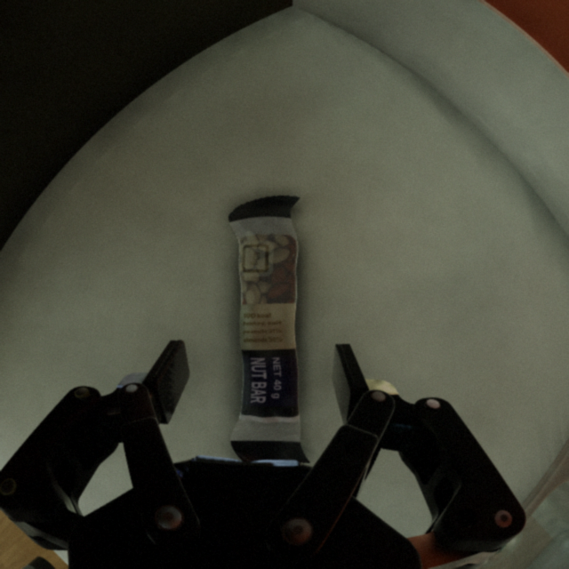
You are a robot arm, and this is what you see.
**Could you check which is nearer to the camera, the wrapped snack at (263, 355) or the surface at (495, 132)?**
The wrapped snack at (263, 355), by the look of it.

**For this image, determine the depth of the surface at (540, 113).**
The surface at (540, 113) sits about 0.137 m away.

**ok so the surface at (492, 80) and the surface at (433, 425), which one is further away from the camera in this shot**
My answer is the surface at (492, 80).

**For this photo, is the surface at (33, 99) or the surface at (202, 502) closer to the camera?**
The surface at (202, 502).

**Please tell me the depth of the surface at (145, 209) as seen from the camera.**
I'd say 0.190 m.

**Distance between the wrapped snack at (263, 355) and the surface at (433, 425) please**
0.100 m or so.

